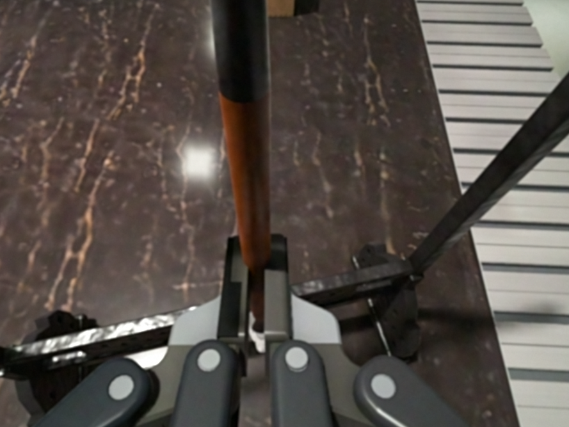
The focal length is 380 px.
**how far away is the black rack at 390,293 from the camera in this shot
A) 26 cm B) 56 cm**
A

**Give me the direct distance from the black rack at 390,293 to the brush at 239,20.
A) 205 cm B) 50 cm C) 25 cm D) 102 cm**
C

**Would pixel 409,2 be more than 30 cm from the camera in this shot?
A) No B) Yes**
B

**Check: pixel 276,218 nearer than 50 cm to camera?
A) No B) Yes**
B

